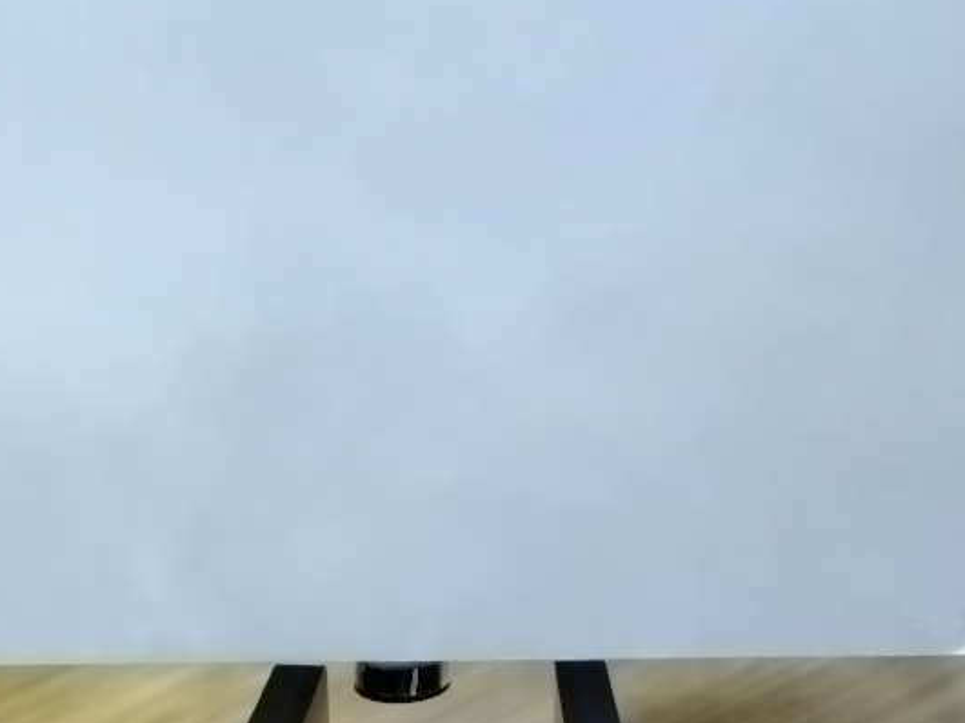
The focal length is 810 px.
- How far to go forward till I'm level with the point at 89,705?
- about 0.124 meters
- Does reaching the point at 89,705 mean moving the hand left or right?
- left
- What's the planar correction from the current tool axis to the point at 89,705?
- left 0.119 meters, down 0.075 meters
